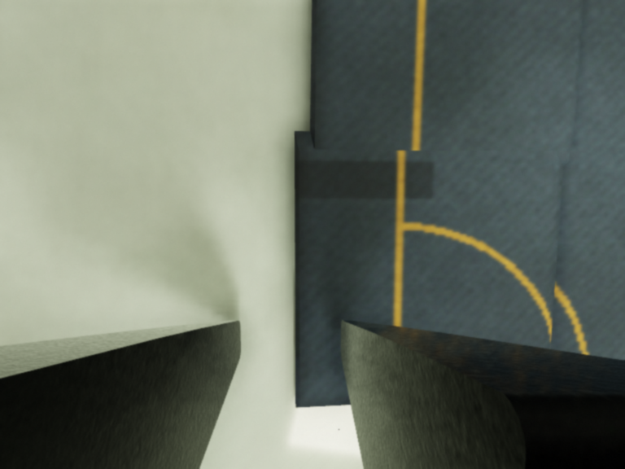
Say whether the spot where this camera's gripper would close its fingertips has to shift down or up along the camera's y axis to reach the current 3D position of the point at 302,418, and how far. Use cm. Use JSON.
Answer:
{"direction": "down", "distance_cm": 3.0}

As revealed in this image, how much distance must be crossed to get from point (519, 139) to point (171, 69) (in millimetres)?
102

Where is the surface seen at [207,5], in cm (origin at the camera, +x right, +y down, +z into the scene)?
(-2.9, -6.3, 10.0)

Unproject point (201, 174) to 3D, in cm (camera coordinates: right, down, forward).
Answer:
(-3.2, -1.7, 10.4)

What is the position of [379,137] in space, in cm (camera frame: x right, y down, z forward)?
(1.9, -2.8, 10.3)

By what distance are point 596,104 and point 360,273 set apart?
3.41 inches

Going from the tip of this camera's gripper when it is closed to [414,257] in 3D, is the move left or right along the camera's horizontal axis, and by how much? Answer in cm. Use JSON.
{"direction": "right", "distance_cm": 3.6}

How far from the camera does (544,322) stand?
0.370 ft

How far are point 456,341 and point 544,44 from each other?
101 millimetres

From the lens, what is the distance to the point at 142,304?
10.6 cm

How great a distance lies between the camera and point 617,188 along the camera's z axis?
11.1 centimetres

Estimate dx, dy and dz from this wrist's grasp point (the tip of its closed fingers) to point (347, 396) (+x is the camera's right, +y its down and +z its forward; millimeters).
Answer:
(16, 20, 9)

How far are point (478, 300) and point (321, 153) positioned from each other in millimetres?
65

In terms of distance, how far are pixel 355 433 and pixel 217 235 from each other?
76 mm

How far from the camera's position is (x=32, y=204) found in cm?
10.0

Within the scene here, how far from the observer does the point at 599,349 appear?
116 mm

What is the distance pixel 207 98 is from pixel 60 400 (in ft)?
0.286

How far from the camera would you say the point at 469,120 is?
10.5 cm

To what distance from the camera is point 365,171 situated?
0.338 feet

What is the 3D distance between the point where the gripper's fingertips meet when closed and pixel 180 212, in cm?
4.8

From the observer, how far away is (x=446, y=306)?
0.358ft

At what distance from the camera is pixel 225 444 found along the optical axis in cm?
11.2
